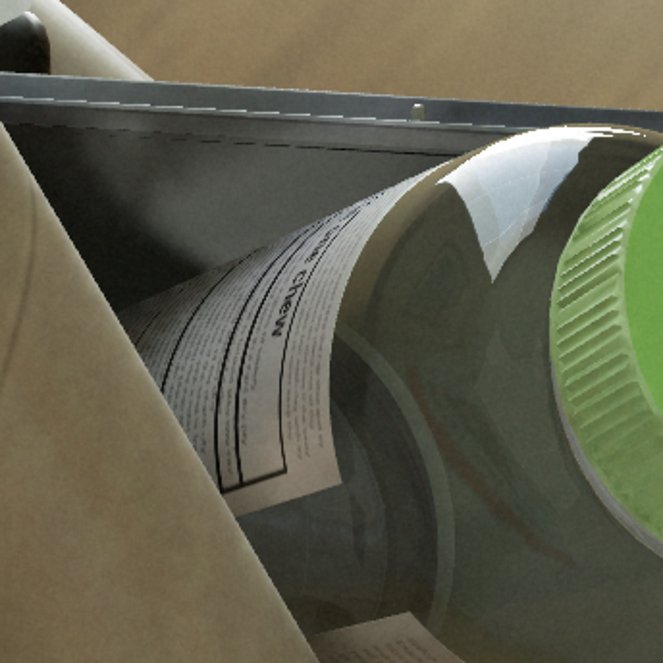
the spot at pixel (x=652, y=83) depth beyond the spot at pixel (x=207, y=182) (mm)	1170
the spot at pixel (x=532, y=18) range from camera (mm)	1676
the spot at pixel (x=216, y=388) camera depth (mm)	452
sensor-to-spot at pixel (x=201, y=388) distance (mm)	456
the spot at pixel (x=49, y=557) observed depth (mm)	413
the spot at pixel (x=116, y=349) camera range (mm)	423
